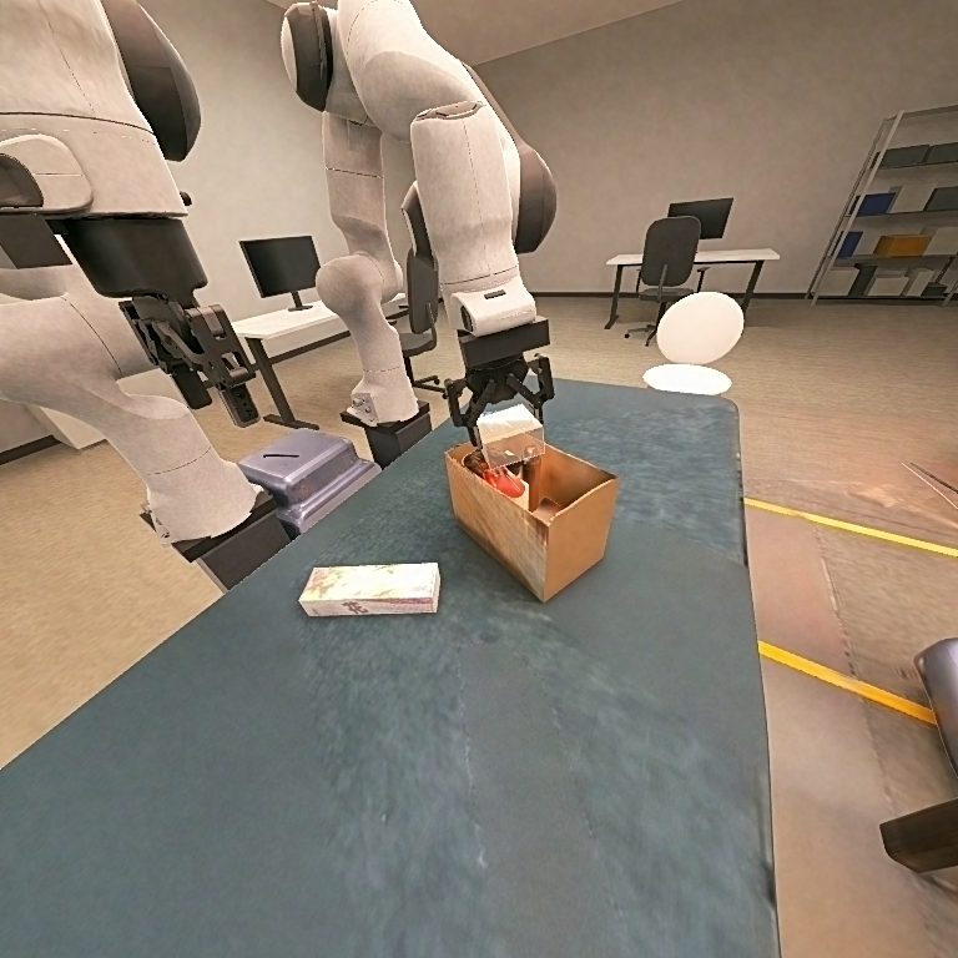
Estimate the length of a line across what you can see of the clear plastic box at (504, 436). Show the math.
True size ≈ 8.4 cm
Edge pixels: (481, 444), (542, 425)
Apparent size = √((542 - 481)² + (444 - 425)²) = 64 px
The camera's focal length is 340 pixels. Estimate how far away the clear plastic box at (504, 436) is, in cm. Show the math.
Distance from the camera = focal length × true size / apparent size = 340 × 8.4 / 64 = 44.6 cm
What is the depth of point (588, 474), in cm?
49.7
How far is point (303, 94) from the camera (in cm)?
51.9
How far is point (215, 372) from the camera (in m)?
0.293
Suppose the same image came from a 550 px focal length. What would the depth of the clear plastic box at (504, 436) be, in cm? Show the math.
Distance from the camera = focal length × true size / apparent size = 550 × 8.4 / 64 = 72.2 cm
